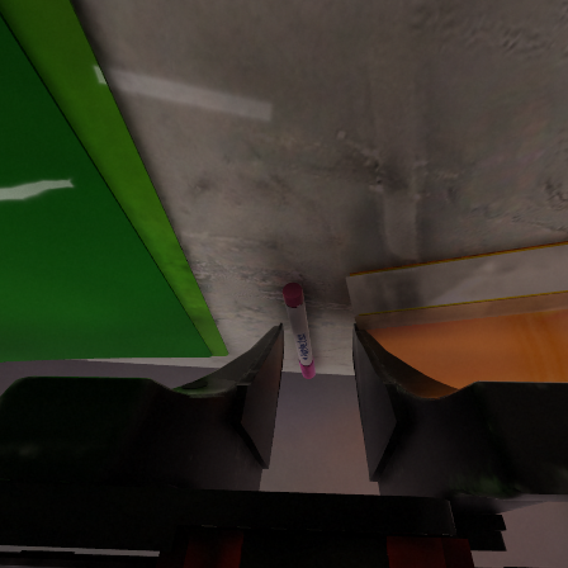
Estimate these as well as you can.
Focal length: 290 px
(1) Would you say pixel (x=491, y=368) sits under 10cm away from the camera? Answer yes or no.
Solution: no
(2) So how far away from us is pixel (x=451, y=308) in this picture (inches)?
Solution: 4.7in
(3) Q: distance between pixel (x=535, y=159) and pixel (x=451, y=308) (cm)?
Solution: 6.4cm
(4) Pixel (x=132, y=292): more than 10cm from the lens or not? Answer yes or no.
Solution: yes
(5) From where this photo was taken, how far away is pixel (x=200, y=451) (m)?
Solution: 0.061m
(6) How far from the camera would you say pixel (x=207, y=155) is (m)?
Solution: 0.082m
